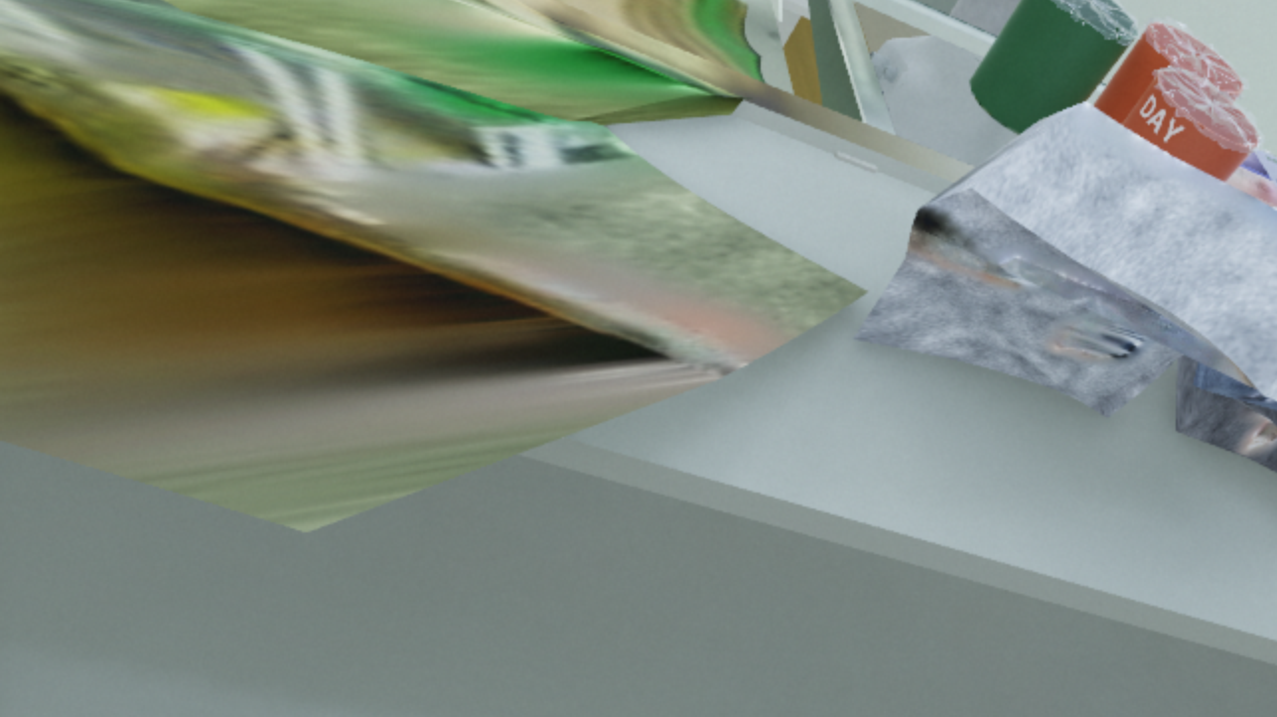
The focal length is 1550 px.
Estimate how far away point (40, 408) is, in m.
0.440
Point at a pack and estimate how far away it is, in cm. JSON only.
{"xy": [203, 322], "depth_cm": 48.3}
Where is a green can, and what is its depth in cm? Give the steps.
Position in the image: (1025, 76)
Endpoints: (1009, 18), (1094, 91)
Size in pixels = sqrt((1094 - 1009)^2 + (91 - 18)^2) = 112 px
Actual size: about 7.4 cm
Distance from the camera = focal length * actual size / size in pixels = 1550 * 7.4 / 112 = 102.4 cm
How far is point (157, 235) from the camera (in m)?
0.496
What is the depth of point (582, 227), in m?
0.665
